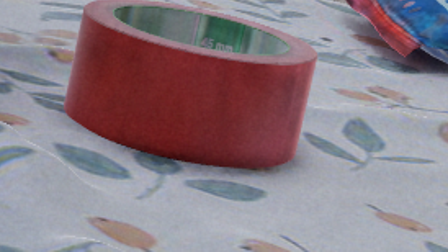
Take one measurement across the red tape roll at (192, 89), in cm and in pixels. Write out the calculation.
True size ≈ 9.7 cm
Edge pixels: (73, 59), (305, 109)
Size in the image = sqrt((305 - 73)^2 + (109 - 59)^2) = 237 px
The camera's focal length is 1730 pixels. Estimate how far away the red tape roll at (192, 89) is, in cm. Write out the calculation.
Depth = focal length * true size / size in the image = 1730 * 9.7 / 237 = 70.8 cm
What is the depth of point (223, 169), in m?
0.693
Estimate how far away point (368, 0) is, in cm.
105.3
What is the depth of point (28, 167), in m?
0.597
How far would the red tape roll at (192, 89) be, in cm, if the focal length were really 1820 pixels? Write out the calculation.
Depth = focal length * true size / size in the image = 1820 * 9.7 / 237 = 74.5 cm
